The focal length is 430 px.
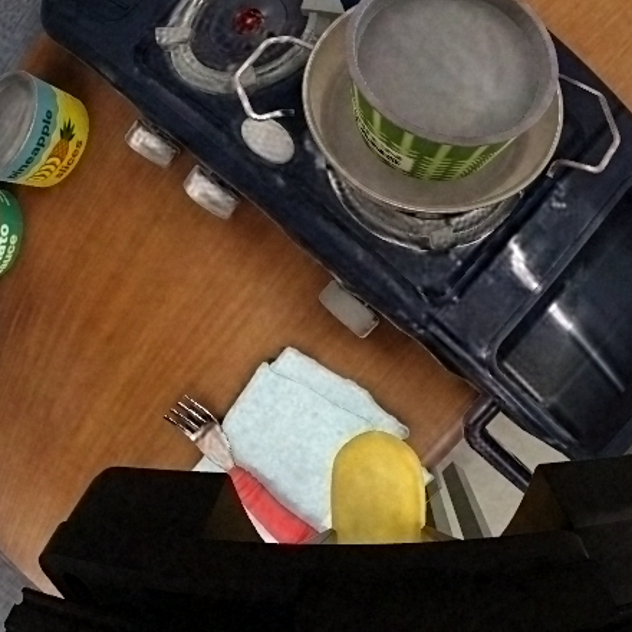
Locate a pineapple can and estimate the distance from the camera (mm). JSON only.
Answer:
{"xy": [42, 160], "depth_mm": 205}

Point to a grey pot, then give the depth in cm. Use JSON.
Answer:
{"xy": [326, 76], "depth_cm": 15.2}

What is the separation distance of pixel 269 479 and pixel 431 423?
0.098 meters

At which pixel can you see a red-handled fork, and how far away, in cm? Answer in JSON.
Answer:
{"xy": [270, 520], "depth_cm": 22.1}

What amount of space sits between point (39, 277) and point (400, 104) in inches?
9.71

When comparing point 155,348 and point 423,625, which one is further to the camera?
point 155,348

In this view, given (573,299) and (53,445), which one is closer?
(573,299)

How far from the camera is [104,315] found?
9.55 inches

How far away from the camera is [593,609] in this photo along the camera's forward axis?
0.025 meters

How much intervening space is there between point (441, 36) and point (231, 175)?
10.3cm

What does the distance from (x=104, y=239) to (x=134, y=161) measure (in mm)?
49

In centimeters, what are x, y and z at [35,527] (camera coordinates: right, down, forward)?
(-23.9, 16.4, 27.4)

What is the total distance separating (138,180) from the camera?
0.758ft

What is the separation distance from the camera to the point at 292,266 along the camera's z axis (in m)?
0.226

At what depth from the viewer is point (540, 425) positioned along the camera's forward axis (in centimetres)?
17.3

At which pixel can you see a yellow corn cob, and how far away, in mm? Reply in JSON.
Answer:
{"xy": [374, 470], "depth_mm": 125}

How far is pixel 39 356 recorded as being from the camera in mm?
253

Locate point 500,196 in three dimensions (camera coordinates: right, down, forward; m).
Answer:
(0.060, -0.041, 0.130)

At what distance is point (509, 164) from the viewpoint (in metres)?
0.155

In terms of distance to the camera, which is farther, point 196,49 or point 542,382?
point 542,382

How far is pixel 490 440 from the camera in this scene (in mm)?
178
